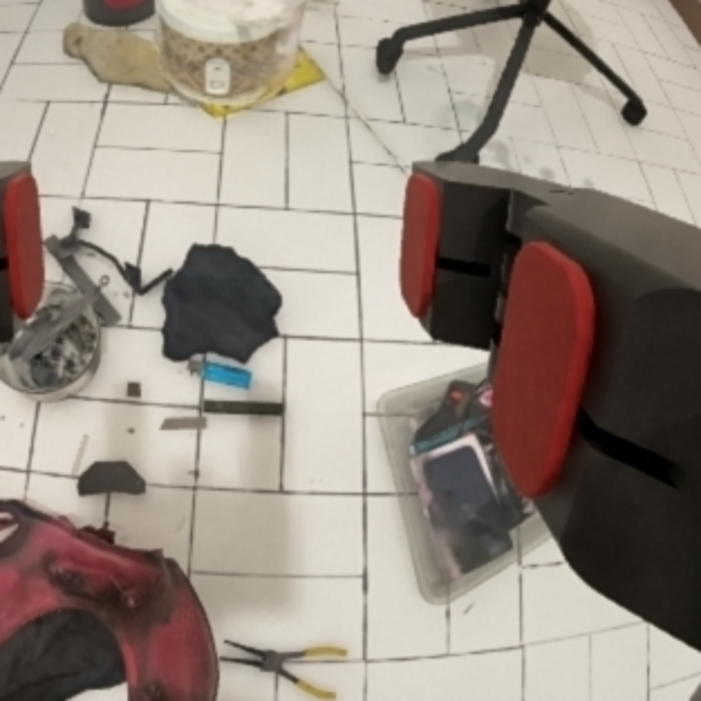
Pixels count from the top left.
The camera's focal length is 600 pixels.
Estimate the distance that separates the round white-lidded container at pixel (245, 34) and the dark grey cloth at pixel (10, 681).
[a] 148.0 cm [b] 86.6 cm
[b]
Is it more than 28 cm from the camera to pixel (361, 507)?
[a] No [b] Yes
[b]
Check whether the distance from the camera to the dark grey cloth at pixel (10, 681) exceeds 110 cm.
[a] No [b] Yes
[a]
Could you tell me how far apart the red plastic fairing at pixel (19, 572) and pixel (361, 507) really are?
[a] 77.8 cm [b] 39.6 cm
[b]
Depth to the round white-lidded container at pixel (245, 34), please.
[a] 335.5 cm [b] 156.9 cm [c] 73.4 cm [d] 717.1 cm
[c]
